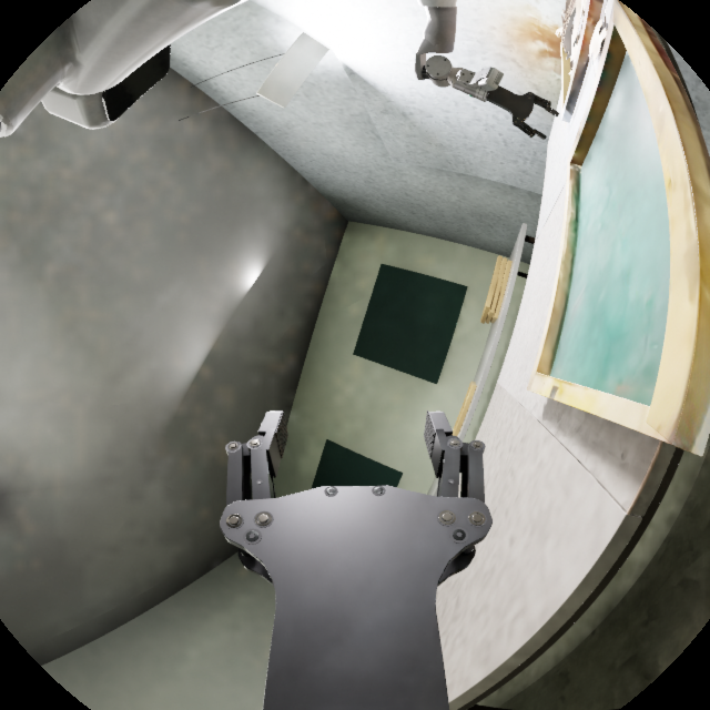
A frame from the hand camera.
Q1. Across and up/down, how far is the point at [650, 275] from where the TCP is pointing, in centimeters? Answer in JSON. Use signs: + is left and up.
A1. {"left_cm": -25.0, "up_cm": 8.6}

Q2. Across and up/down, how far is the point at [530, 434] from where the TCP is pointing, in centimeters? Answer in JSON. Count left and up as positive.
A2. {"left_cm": -30.5, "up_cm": -22.4}

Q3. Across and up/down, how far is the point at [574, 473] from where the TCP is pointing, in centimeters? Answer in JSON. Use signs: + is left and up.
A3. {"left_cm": -22.8, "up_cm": -11.9}

